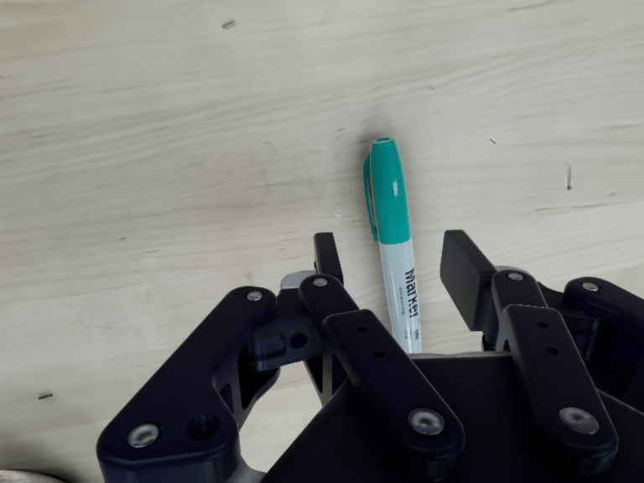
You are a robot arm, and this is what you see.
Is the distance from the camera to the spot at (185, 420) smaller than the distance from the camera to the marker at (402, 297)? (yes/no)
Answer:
yes
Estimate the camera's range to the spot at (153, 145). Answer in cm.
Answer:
20.8 cm
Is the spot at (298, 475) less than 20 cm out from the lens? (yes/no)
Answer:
yes
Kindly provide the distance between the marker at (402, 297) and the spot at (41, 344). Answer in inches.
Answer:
7.8 in
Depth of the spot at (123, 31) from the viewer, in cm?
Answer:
18.9 cm
